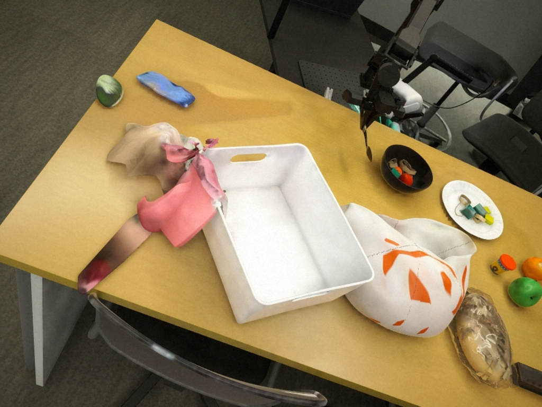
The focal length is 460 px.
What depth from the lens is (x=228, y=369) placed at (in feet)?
4.089

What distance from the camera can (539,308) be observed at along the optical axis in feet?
4.397

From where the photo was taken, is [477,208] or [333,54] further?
[333,54]

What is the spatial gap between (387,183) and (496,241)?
0.406 meters

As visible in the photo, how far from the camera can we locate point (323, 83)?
6.079 feet

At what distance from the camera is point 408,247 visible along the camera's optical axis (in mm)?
1075

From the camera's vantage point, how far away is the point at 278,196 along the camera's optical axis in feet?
3.964

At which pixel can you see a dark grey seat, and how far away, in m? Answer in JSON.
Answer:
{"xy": [523, 158], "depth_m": 2.261}

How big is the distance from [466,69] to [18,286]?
2326 mm

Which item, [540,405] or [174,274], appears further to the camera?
[540,405]

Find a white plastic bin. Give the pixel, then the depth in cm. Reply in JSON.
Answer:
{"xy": [321, 260], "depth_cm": 110.6}

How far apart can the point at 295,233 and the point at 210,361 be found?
0.425 meters

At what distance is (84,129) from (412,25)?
2.980 feet

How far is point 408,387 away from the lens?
1.026 meters

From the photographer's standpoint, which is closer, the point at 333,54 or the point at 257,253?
the point at 257,253

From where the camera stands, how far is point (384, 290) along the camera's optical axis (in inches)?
40.29

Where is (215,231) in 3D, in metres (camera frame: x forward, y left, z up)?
(0.971, 0.118, -0.059)

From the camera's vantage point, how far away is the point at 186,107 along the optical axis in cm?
127.4

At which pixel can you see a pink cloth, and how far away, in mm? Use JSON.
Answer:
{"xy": [178, 224], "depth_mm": 975}

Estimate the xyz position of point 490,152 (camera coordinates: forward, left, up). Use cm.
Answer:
(216.8, -103.5, 23.8)
